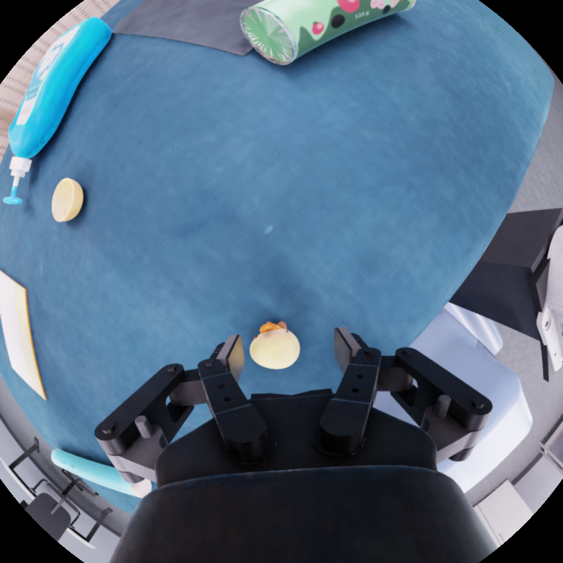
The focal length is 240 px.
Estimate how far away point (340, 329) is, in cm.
14.3
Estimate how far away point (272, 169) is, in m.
0.17
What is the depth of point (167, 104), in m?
0.17
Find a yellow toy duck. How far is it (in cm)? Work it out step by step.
Location: (272, 342)
Endpoints: (255, 362), (292, 332)
Size in pixels = sqrt((292 - 255)^2 + (362 - 332)^2) = 48 px
Physical size: about 3.3 cm
Depth = focal length * physical size / size in pixels = 240 * 3.3 / 48 = 16.5 cm
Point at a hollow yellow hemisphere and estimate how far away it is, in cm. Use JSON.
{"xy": [62, 194], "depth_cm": 17.3}
